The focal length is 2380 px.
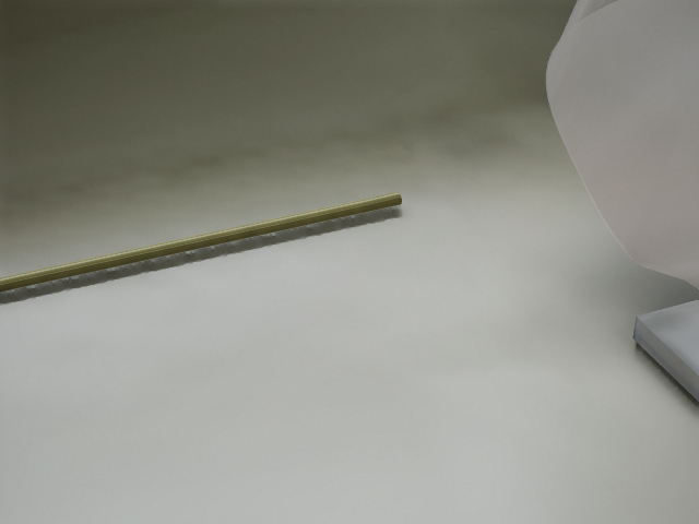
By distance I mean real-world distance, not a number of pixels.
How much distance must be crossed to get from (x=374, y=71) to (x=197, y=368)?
0.126 metres

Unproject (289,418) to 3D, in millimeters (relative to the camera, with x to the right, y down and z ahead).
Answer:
(-12, 31, 464)

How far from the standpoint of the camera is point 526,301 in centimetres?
50.1

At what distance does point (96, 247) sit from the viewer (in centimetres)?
50.8

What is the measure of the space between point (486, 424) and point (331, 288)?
0.053 m

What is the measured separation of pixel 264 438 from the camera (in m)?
0.459

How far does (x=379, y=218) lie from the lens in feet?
1.716

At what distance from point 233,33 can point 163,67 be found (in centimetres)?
2.4

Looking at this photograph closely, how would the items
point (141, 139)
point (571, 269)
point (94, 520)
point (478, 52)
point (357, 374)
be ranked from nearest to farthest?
point (94, 520) → point (357, 374) → point (571, 269) → point (141, 139) → point (478, 52)

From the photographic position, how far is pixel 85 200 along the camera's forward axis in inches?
20.58

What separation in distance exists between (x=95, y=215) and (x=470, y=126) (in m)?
0.095

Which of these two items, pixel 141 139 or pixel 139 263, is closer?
pixel 139 263

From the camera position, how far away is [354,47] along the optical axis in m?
0.584

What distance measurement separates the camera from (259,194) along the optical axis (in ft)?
1.733

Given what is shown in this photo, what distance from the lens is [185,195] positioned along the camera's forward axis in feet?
1.727

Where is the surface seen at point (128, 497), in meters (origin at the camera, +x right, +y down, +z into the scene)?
(-0.041, 0.044, 0.443)

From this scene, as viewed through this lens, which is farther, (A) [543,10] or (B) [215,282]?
(A) [543,10]

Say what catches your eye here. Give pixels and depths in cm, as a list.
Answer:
- thin yellow rod (368, 204): 52.1 cm
